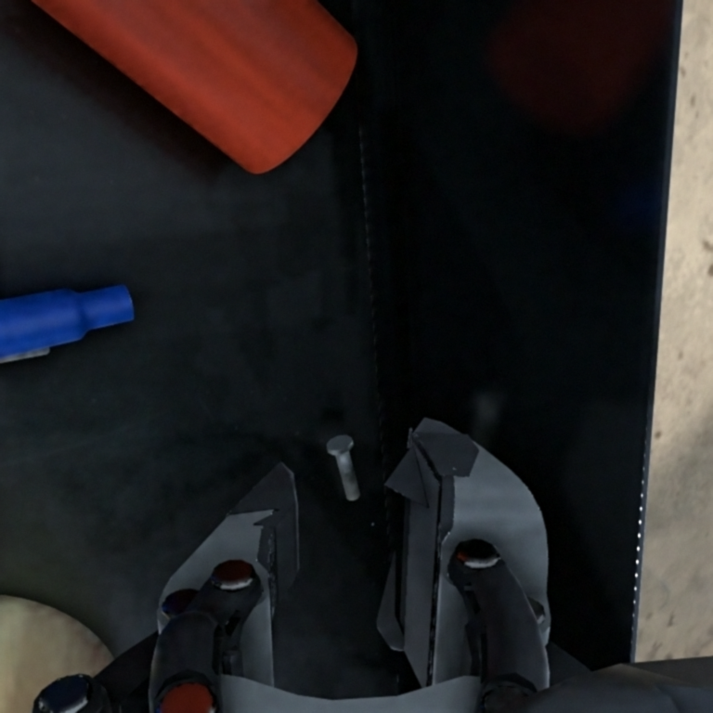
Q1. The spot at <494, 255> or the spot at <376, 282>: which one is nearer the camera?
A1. spot at <494, 255>

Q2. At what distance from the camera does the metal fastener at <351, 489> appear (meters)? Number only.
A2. 0.209

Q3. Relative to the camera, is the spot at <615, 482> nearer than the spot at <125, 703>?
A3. no

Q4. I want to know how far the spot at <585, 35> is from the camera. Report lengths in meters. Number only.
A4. 0.124

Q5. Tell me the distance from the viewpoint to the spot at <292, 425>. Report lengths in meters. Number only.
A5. 0.199

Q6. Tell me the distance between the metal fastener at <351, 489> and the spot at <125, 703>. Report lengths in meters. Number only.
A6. 0.097

